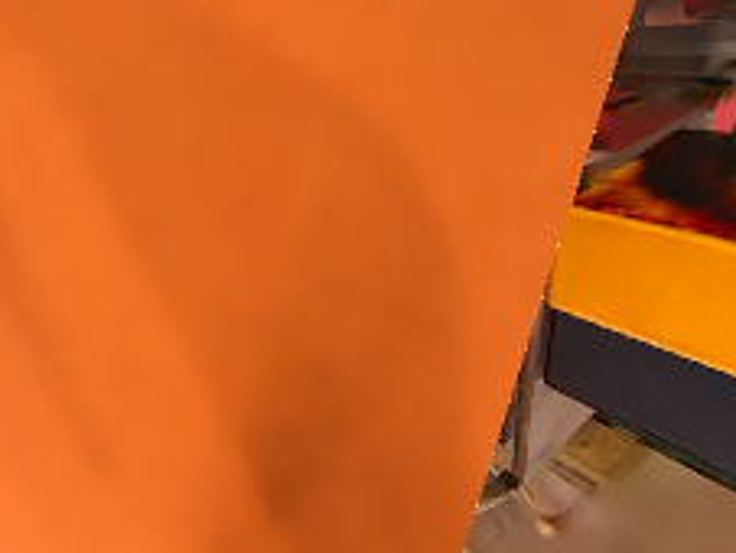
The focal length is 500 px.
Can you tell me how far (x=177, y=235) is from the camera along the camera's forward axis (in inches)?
3.45

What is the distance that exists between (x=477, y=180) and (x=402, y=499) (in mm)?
51

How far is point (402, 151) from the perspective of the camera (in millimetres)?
69

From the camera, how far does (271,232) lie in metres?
0.080

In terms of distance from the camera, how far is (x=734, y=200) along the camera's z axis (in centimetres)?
13.9

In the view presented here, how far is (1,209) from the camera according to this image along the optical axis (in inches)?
4.22

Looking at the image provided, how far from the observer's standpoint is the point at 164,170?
8.5 centimetres

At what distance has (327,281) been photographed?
0.078 m

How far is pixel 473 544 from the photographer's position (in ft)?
2.264

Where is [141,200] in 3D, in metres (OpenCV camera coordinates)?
(-0.045, -0.015, 0.089)

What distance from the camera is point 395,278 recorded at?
0.074m

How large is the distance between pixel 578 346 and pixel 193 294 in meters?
0.119

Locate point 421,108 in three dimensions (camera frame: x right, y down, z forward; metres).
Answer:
(0.005, -0.022, 0.067)

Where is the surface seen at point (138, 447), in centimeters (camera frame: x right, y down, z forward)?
(-5.4, 3.9, 10.6)
